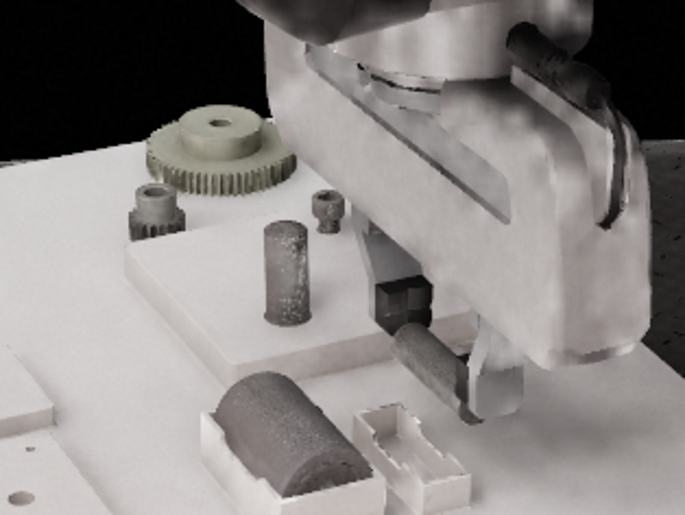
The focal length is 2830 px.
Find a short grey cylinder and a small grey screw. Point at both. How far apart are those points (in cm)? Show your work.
Short grey cylinder: at (286, 280), depth ≈ 101.9 cm
Small grey screw: at (330, 221), depth ≈ 109.2 cm
Gap across the image ≈ 3.0 cm
Depth gap = 109.2 − 101.9 = 7.3 cm
Total distance = √(gap across the image² + depth gap²) = √(3.0² + 7.3²) = 7.9 cm
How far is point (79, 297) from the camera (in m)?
1.07
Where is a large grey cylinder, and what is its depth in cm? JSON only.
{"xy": [265, 404], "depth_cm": 94.2}
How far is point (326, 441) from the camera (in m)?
0.92
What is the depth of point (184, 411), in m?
1.00
